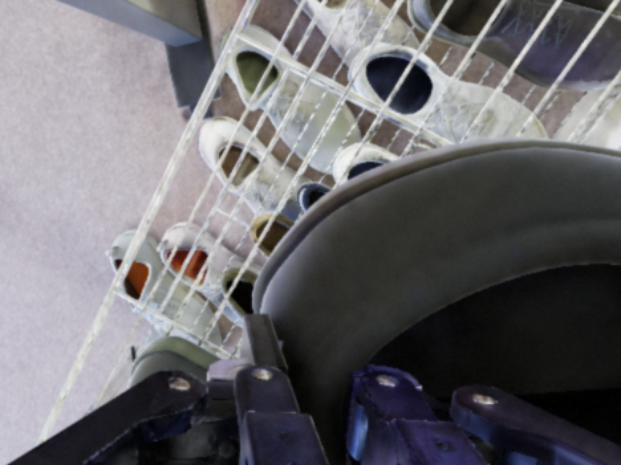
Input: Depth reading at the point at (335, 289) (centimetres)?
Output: 15.3 cm
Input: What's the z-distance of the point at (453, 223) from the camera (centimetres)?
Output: 16.3 cm
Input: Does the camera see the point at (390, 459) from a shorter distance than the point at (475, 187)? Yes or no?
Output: Yes
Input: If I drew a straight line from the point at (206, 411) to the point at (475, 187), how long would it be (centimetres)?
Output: 10.2 cm
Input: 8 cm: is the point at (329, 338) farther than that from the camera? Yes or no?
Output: Yes
